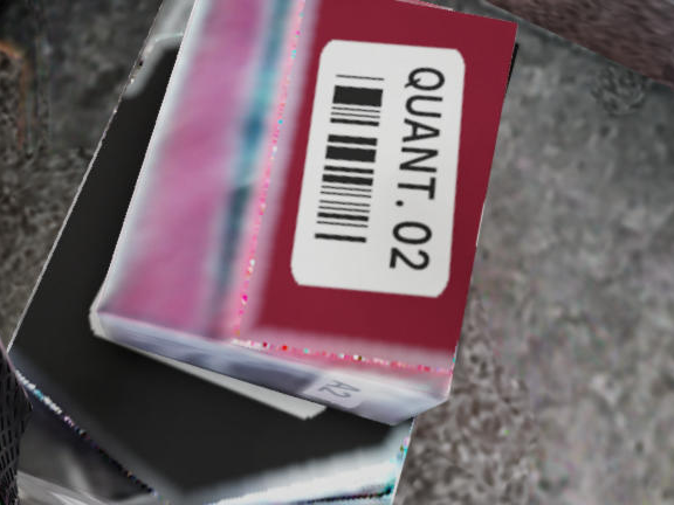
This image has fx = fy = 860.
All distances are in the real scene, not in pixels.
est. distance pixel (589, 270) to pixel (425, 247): 15 centimeters
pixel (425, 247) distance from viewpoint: 20 centimeters
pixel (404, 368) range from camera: 19 centimeters
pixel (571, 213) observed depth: 33 centimeters
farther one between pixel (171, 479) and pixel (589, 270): pixel (589, 270)
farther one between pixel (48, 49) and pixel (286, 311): pixel (48, 49)
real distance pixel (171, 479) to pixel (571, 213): 20 centimeters
